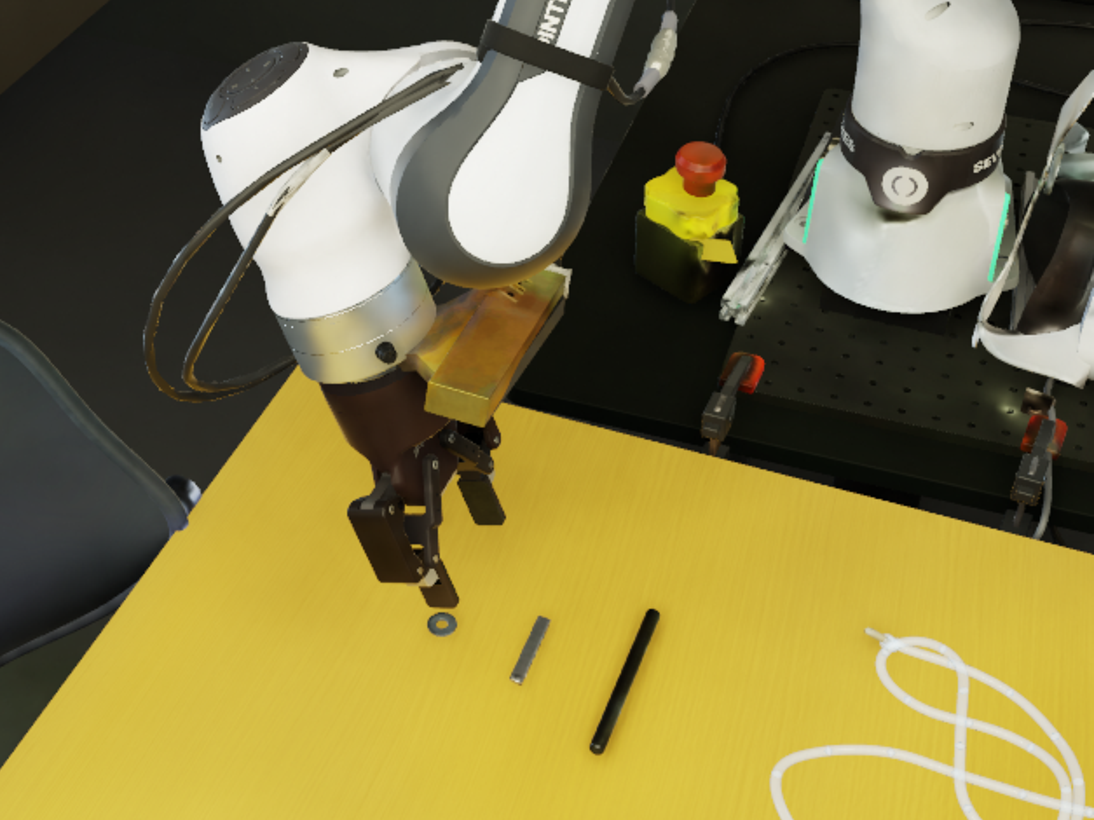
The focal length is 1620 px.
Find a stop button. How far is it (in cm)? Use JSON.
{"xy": [688, 201], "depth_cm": 131.5}
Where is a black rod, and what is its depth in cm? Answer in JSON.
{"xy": [622, 693], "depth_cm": 104.7}
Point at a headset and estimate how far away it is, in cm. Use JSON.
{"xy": [1066, 288], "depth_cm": 116.1}
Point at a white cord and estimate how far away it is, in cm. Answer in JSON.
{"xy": [1070, 805], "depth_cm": 97.0}
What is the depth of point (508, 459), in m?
1.23
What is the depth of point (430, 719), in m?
1.05
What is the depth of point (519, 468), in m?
1.22
